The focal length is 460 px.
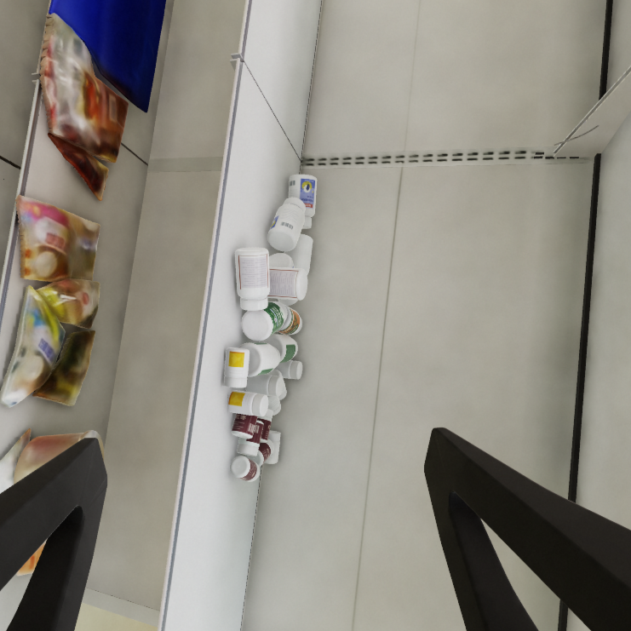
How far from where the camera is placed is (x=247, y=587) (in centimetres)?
79.0

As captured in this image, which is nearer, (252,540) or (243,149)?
(243,149)

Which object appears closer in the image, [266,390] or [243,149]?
[243,149]

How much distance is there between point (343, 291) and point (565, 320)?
35.7 cm

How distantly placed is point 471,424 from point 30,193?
0.787 metres

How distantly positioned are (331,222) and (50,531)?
822 mm

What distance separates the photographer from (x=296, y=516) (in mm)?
791

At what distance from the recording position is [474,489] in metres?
0.088

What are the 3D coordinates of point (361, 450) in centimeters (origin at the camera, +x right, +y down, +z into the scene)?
(7.7, 23.2, 78.4)

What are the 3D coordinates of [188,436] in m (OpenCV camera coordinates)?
(-0.162, 0.155, 0.573)

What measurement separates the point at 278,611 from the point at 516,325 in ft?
2.062

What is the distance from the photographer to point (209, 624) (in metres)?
0.658

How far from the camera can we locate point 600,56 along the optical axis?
803mm

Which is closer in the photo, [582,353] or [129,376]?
[582,353]

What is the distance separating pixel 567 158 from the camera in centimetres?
78.6

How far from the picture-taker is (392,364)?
2.615 feet

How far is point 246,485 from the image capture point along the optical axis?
2.487 ft
